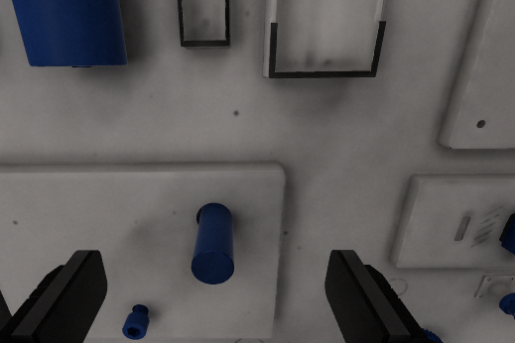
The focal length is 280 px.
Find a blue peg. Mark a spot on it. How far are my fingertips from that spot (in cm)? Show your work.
Where the fingertips would meet: pixel (216, 259), depth ≈ 11.4 cm
Blue peg: pixel (217, 224), depth ≈ 11.6 cm
Forward = object depth − fingertip depth = 11.6 − 11.4 = 0.2 cm
Right of the fingertips ≈ 0.0 cm
Down from the fingertips ≈ -1.3 cm
Distance = √(forward² + right² + down²) = √(0.2² + 0.0² + (-1.3)²) = 1.3 cm
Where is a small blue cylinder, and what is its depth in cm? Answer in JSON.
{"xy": [136, 329], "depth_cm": 15.3}
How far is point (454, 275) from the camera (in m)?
0.164
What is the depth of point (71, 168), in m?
0.132
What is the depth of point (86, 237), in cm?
14.0
